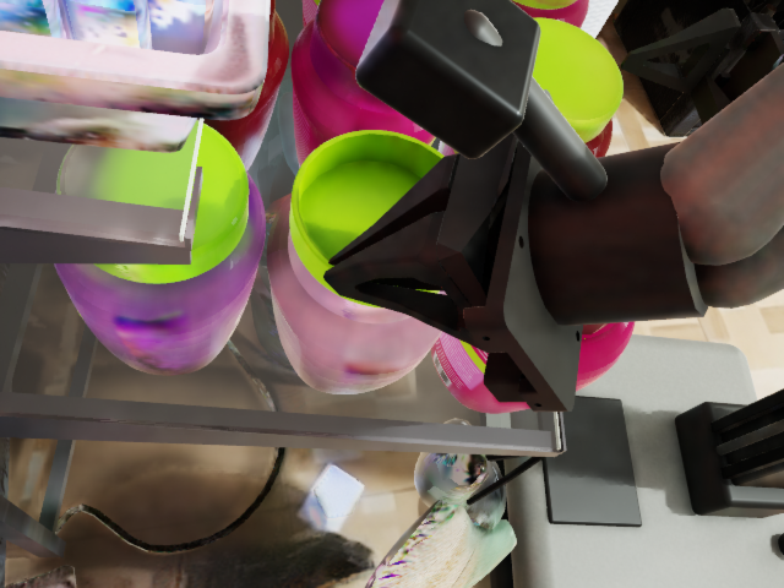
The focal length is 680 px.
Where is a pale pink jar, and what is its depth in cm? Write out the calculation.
Position in the image: (358, 361)
Endpoints: (267, 260), (398, 379)
Size in pixels = √((398 − 267)² + (379 − 260)²) = 177 px
Actual size ≈ 9.6 cm
Depth = focal length × actual size ÷ size in pixels = 680 × 9.6 ÷ 177 = 36.9 cm
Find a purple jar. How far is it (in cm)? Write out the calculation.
Position in the image: (190, 315)
Endpoints: (93, 333), (263, 249)
Size in pixels = √((263 − 93)² + (333 − 249)²) = 190 px
Actual size ≈ 9.5 cm
Depth = focal length × actual size ÷ size in pixels = 680 × 9.5 ÷ 190 = 34.0 cm
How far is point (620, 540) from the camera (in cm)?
99.6
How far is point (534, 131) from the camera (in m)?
0.19
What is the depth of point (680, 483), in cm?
106.2
